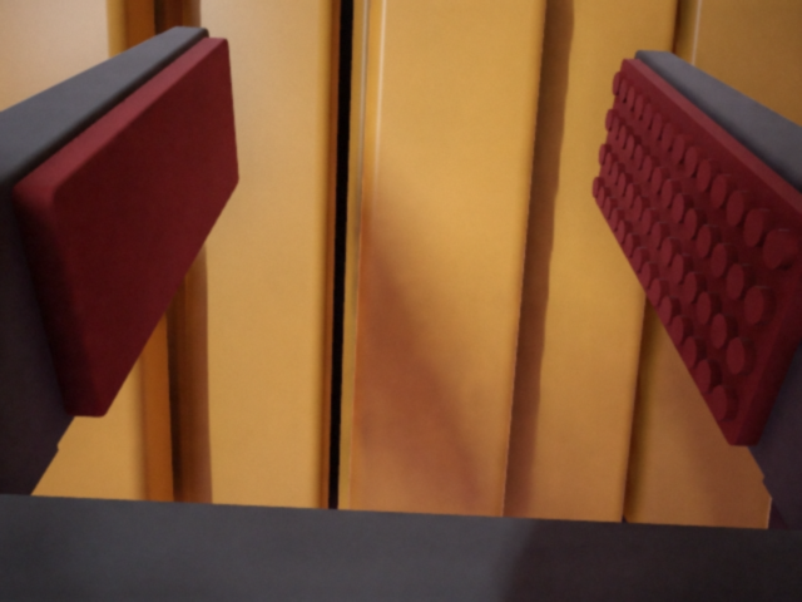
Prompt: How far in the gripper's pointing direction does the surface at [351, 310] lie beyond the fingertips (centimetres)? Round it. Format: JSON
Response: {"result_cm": 3}

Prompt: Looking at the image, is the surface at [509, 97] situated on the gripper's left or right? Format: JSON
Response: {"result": "right"}

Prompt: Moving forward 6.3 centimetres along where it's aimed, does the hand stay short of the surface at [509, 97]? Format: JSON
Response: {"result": false}

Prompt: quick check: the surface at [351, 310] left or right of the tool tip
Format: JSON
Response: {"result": "left"}

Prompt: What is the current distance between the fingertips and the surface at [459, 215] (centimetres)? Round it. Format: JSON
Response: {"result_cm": 3}

